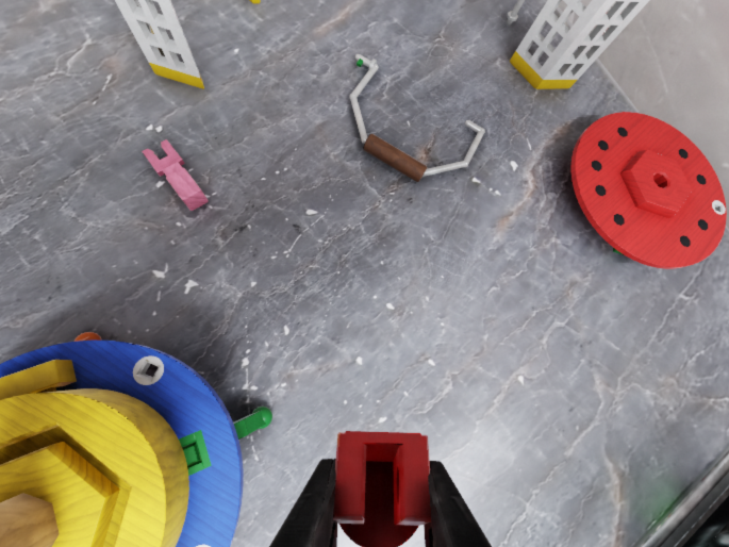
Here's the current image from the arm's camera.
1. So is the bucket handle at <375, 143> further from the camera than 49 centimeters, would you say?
no
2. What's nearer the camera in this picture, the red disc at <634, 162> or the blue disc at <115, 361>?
the blue disc
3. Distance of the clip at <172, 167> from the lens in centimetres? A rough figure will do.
28 centimeters
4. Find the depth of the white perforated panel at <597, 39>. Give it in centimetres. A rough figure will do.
32 centimeters
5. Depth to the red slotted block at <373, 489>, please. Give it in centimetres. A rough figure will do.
10 centimeters
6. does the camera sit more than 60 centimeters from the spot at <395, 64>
no
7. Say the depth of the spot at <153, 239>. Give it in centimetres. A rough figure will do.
27 centimeters
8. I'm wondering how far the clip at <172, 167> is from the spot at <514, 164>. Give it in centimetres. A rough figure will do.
31 centimeters
